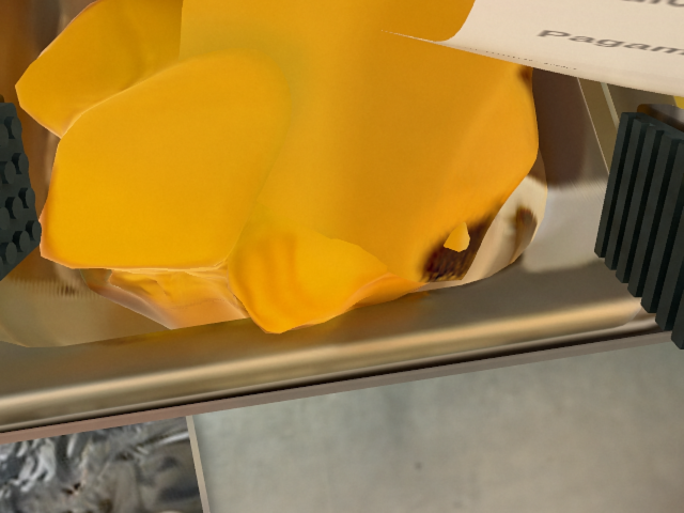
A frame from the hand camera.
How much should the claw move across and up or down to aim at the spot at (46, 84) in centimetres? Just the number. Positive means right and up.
-6, 1

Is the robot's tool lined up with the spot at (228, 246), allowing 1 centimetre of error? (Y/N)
N.

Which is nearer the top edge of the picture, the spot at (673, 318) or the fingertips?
The fingertips.

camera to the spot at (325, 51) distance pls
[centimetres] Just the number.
14

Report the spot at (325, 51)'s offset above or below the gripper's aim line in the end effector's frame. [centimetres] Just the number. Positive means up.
1

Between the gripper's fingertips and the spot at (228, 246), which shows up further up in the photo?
The gripper's fingertips.

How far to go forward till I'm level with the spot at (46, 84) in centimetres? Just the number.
4

